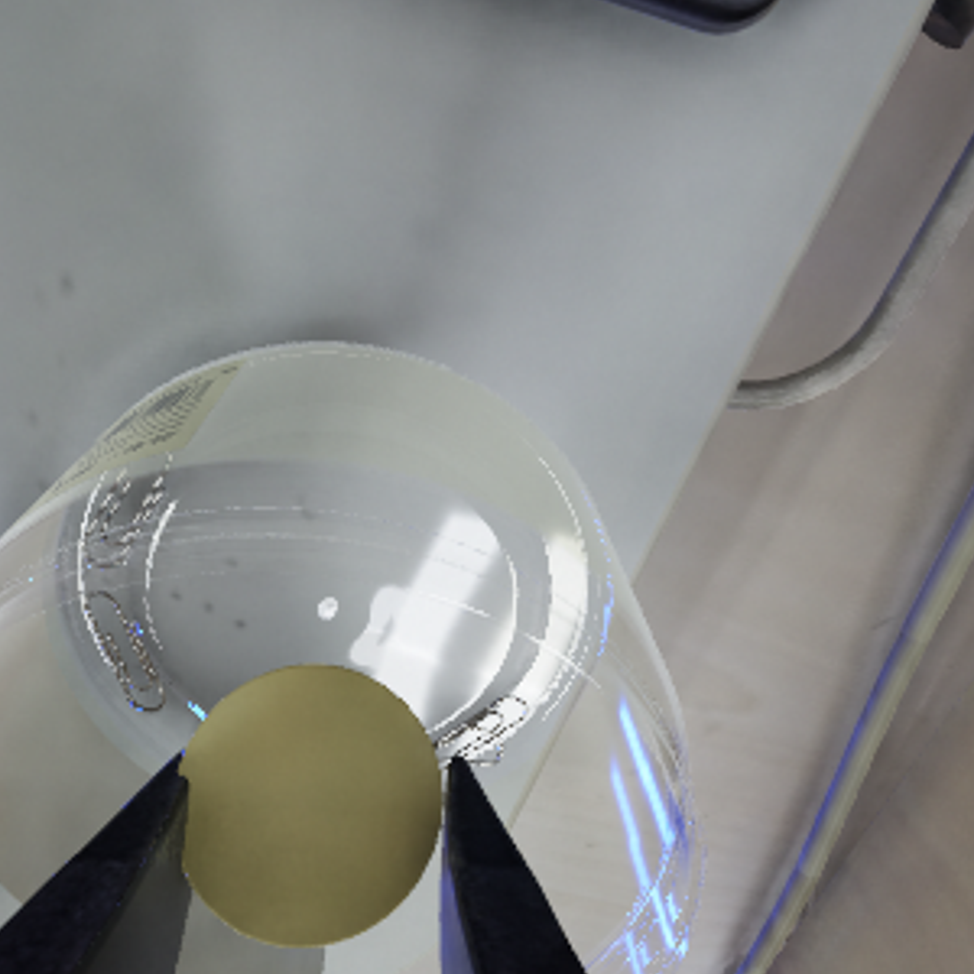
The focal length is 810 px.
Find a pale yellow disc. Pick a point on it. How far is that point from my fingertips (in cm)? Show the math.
Where the fingertips would meet: at (316, 793), depth ≈ 10.5 cm
Pale yellow disc: at (306, 741), depth ≈ 9.7 cm
Ahead = object depth − fingertip depth = 9.7 − 10.5 = -0.8 cm
Right of the fingertips ≈ 0.0 cm
Down from the fingertips ≈ -0.8 cm
Straight-line distance = √(ahead² + right² + down²) = √((-0.8)² + 0.0² + (-0.8)²) = 1.1 cm
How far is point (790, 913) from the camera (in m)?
0.275
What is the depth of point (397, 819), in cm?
9.5
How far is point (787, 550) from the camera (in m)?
0.224
